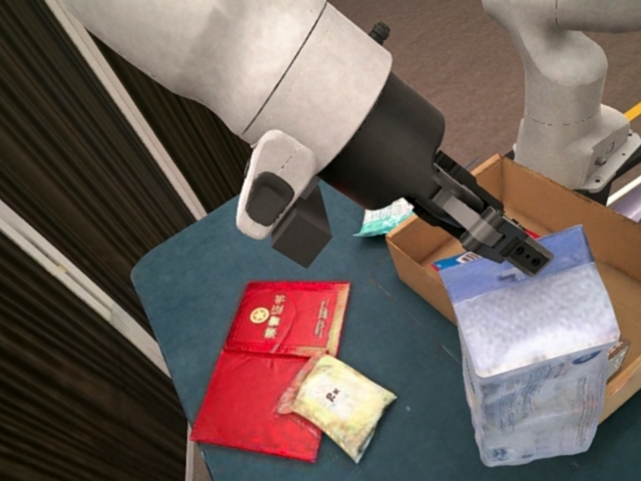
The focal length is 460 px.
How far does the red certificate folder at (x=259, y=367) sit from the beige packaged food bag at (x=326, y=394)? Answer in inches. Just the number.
5.8
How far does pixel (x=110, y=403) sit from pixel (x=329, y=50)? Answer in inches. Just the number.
46.1
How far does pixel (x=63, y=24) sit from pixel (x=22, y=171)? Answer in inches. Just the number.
17.9
